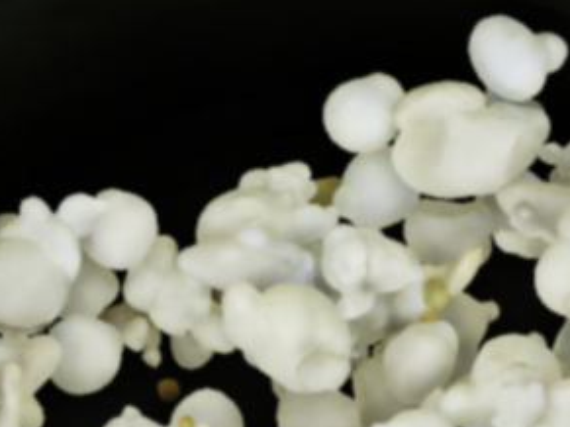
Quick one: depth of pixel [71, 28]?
0.718 metres
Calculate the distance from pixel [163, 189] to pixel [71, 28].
0.032 metres
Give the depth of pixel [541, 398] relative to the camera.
0.688 metres
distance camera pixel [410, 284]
0.710 metres
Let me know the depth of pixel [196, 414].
0.703 metres
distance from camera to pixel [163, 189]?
0.737 metres
